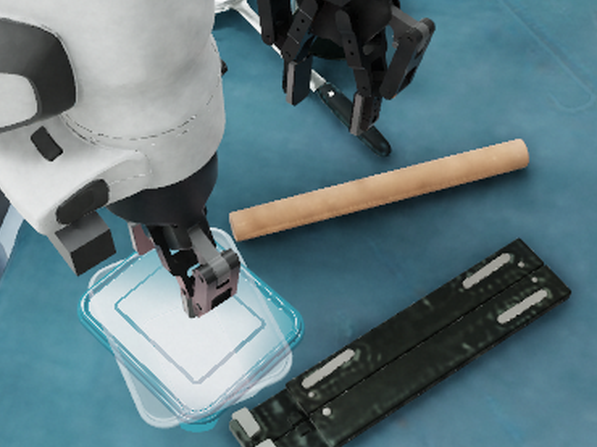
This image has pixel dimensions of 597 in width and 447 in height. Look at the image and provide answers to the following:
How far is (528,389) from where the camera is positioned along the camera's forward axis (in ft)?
2.772

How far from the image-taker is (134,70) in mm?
521

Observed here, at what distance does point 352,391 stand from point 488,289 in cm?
13.6

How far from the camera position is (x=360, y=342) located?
0.853 meters

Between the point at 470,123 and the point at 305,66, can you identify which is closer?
the point at 305,66

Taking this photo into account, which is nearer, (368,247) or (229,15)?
(368,247)

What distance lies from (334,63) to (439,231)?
0.658 ft

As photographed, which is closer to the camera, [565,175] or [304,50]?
[304,50]

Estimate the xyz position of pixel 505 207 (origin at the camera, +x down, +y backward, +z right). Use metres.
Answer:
(-0.013, -0.937, 0.169)

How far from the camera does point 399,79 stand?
2.562 feet

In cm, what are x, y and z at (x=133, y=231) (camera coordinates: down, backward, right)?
(0.5, -75.2, -11.0)

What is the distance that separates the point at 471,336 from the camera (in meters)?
0.854

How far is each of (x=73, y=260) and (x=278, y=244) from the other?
1.136ft

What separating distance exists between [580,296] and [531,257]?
0.155 feet

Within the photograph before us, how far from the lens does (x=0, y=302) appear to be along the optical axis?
35.30 inches

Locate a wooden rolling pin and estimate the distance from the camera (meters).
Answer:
[308,207], 0.914 meters

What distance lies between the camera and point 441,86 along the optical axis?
3.316ft

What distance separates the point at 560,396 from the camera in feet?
2.761

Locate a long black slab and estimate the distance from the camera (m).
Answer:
(304, 417), 0.828 m
